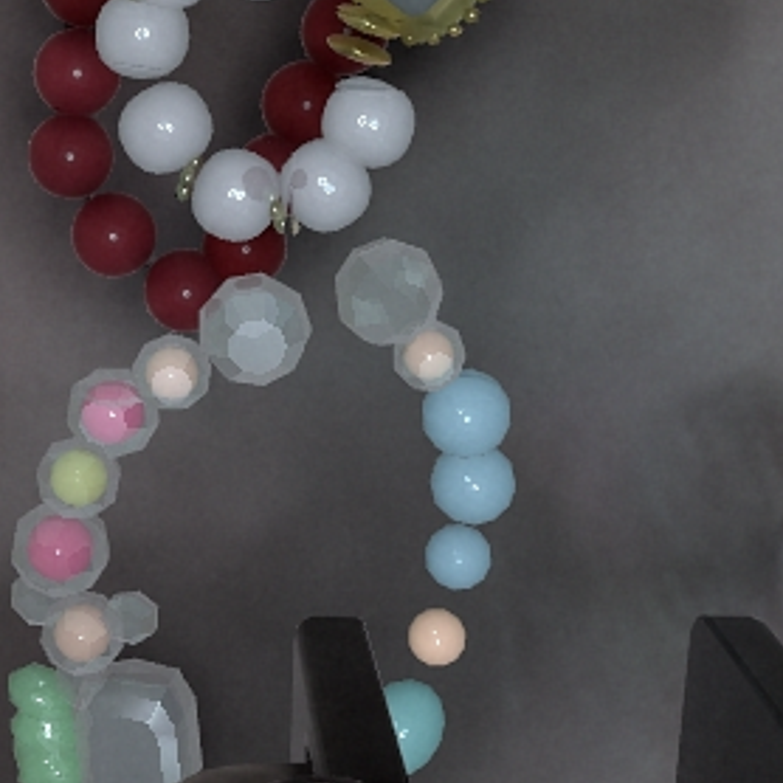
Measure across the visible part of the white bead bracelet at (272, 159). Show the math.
True size ~ 3.0 cm
Edges: (135, 163), (402, 156)
Apparent size = sqrt((402 - 135)**2 + (163 - 156)**2) = 267 px
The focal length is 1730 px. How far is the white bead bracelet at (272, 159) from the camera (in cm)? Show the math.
Distance = focal length * true size / apparent size = 1730 * 3.0 / 267 = 19.4 cm
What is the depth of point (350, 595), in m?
0.225
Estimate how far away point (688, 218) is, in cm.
21.1
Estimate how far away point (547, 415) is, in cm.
21.8
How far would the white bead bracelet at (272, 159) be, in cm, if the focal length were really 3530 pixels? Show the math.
Distance = focal length * true size / apparent size = 3530 * 3.0 / 267 = 39.7 cm
